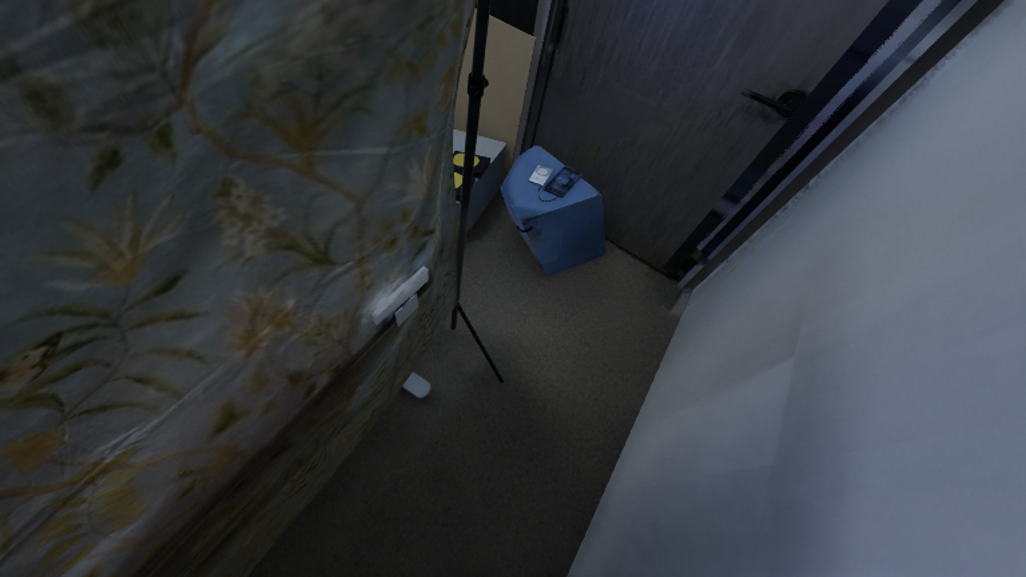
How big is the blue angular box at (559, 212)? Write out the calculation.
Physical size ~ 63.5 cm
Edge pixels: (522, 153), (589, 260)
Apparent size = sqrt((589 - 522)**2 + (260 - 153)**2) = 126 px
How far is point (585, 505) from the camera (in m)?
1.393
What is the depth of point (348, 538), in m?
1.234
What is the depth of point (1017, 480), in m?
0.368
